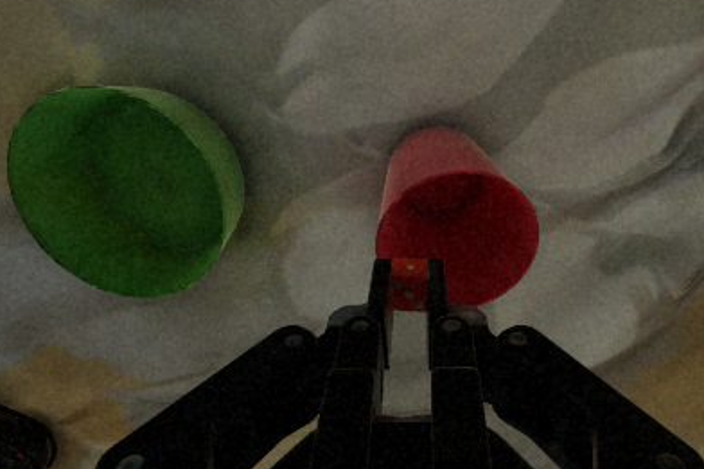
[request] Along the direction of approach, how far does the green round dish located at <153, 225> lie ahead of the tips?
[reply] Still 12.5 cm.
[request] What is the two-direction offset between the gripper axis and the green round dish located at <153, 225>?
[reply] Move 16.7 cm left and 4.1 cm down.
